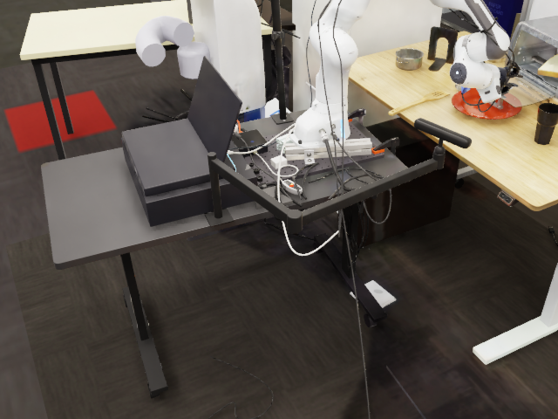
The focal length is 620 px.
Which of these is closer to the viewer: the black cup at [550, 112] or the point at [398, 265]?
The black cup at [550, 112], it seems.

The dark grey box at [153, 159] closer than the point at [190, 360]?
Yes.

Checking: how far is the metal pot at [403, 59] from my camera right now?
Roughly 2.63 m from the viewpoint.

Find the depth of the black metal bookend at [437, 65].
Its depth is about 2.68 m.

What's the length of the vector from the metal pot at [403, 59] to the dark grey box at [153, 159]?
Straight line: 1.22 m.

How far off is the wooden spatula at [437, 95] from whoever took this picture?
That's 2.44 m.

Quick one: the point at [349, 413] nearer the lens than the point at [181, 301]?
Yes.

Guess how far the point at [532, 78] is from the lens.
The camera is 2.37 m from the point at [532, 78].

